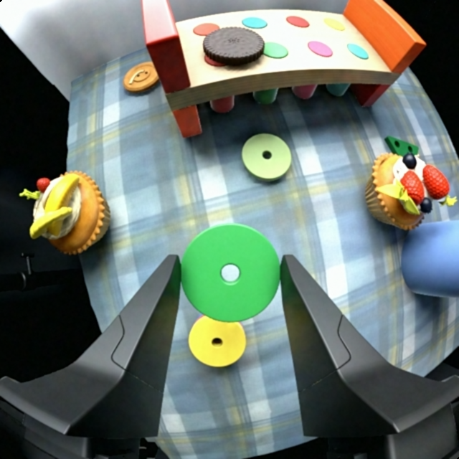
the wooden bench at column 355, row 48 left or right of hand ... Right.
the strawberry cupcake at column 387, row 200 separation from fingertips ... 143 mm.
gap fingertips the cupcake at column 62, row 207 ... 118 mm.
left or right from the jaws to the dark round disc at column 247, row 49 ... Right.
